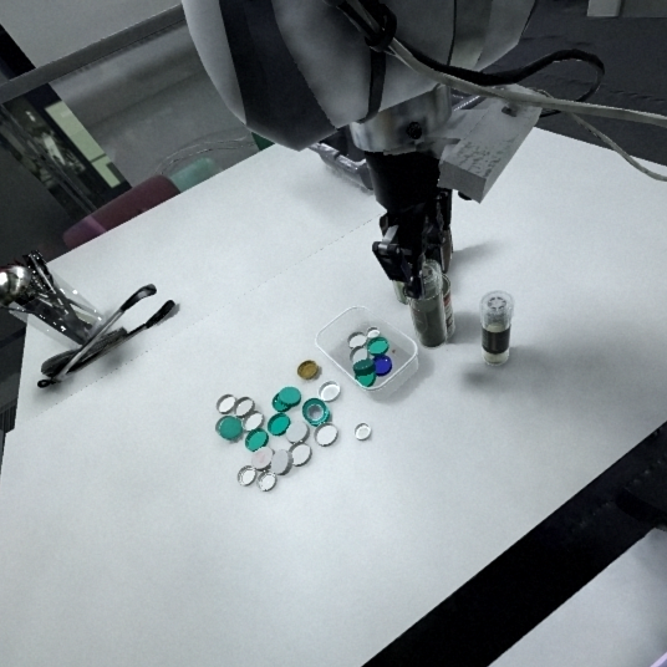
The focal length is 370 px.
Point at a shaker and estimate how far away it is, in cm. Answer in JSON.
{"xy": [434, 307], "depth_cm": 47.0}
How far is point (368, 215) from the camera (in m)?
0.964
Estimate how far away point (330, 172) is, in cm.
116.0
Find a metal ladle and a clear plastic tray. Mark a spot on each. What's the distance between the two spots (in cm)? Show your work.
Metal ladle: pixel (1, 295), depth ≈ 65.7 cm
Clear plastic tray: pixel (352, 317), depth ≈ 72.3 cm
Offset across the image ≈ 62.3 cm
Depth offset = 72.3 - 65.7 = 6.6 cm
Total distance = sqrt(offset across the image^2 + depth offset^2) = sqrt(62.3^2 + 6.6^2) = 62.6 cm
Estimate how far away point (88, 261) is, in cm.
120.1
